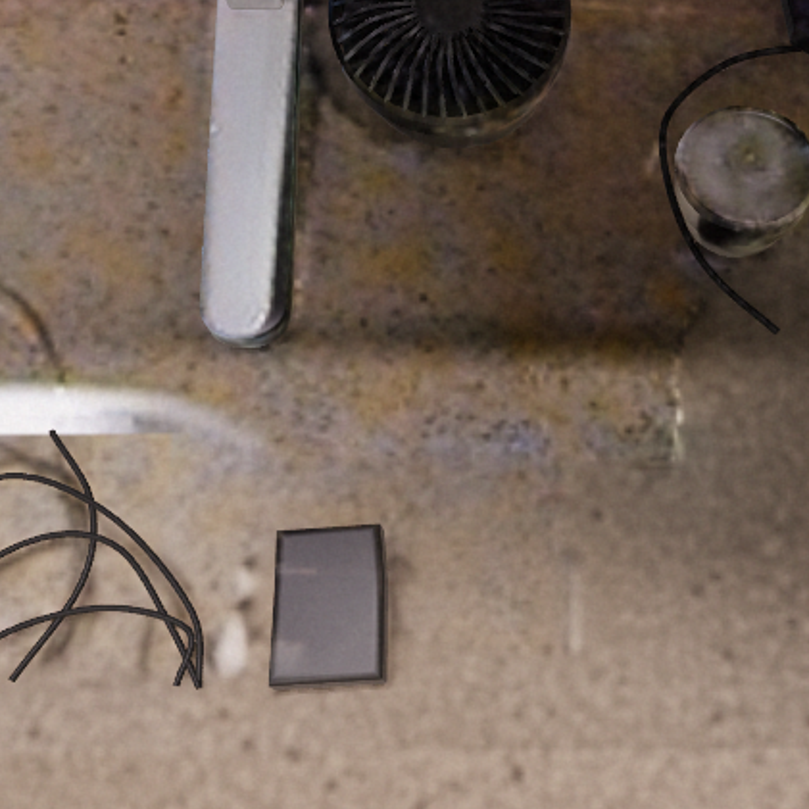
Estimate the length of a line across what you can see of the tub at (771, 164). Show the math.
True size ≈ 12.4 cm
Edges: (746, 106), (746, 257)
Apparent size = 257 − 106 = 151 px
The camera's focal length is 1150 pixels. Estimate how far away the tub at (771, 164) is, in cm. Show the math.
Depth = focal length × true size ÷ apparent size = 1150 × 12.4 ÷ 151 = 94.4 cm
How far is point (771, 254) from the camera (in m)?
1.006
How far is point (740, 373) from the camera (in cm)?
97.3
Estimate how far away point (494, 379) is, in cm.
96.8
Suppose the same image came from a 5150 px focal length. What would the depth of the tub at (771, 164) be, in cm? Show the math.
Depth = focal length × true size ÷ apparent size = 5150 × 12.4 ÷ 151 = 422.9 cm
